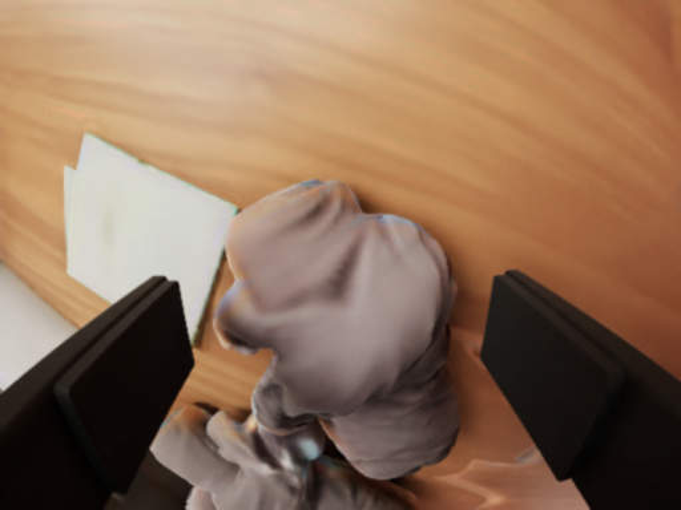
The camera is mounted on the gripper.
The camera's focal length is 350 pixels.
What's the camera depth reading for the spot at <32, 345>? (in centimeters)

11.9 cm.

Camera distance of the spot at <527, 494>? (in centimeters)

16.0 cm.

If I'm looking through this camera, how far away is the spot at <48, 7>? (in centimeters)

7.2 cm.

